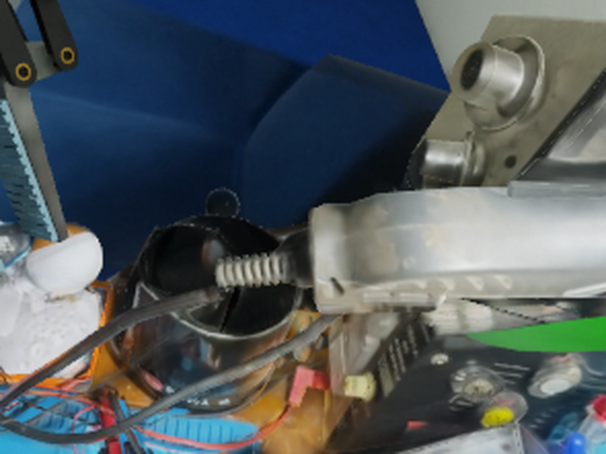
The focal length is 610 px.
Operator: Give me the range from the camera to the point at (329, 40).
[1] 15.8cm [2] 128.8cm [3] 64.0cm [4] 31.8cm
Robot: 2
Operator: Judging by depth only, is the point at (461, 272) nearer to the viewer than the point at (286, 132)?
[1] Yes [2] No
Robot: 1
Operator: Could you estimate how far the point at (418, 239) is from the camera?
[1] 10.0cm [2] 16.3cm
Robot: 2
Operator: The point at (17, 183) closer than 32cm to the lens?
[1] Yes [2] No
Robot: 1
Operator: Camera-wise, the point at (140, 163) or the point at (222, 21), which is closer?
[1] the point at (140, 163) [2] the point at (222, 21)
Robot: 1
